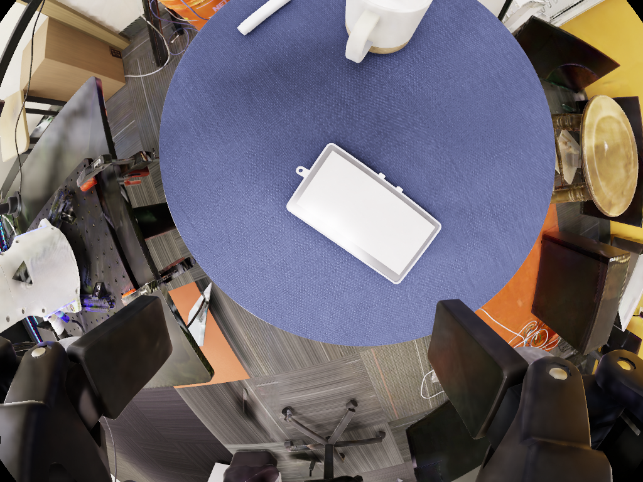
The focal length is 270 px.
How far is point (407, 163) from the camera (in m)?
0.313
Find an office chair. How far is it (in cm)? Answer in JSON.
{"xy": [330, 452], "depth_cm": 117.7}
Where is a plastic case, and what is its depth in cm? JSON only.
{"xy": [332, 198], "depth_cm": 30.5}
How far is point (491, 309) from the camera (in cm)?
112.7
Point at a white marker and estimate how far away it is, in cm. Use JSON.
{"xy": [248, 25], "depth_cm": 26.6}
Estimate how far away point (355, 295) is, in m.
0.355
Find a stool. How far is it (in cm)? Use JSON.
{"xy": [615, 186], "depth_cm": 40.9}
